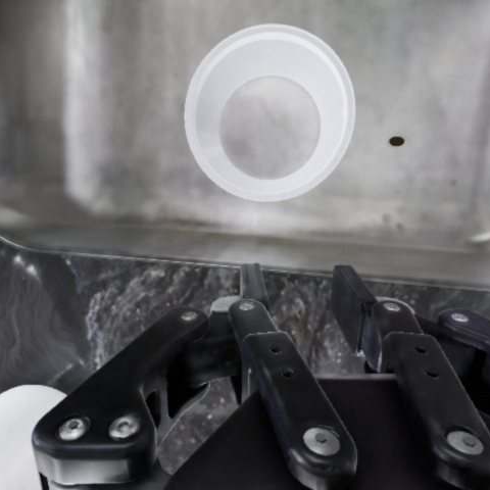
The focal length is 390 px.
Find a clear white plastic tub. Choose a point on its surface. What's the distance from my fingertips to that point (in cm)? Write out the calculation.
Where the fingertips would meet: at (294, 284), depth ≈ 17.0 cm
Clear white plastic tub: at (286, 56), depth ≈ 29.2 cm
Ahead = object depth − fingertip depth = 29.2 − 17.0 = 12.2 cm
Right of the fingertips ≈ 1.5 cm
Down from the fingertips ≈ -15.9 cm
Total distance = √(ahead² + right² + down²) = √(12.2² + 1.5² + (-15.9)²) = 20.1 cm
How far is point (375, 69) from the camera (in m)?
0.322
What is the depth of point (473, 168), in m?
0.322
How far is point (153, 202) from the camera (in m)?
0.357
